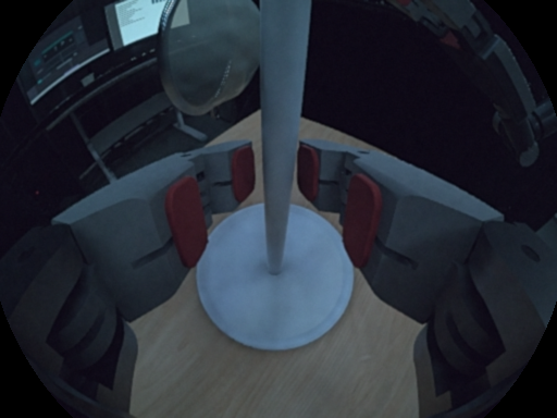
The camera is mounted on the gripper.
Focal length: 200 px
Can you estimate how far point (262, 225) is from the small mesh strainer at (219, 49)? I get 25.0 cm.
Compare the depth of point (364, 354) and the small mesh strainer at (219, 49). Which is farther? Point (364, 354), I'd say.
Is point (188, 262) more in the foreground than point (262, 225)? yep
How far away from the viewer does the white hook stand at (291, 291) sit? I'd estimate 23.3 cm.
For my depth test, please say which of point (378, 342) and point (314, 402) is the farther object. That would be point (378, 342).
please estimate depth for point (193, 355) About 18.8 cm.
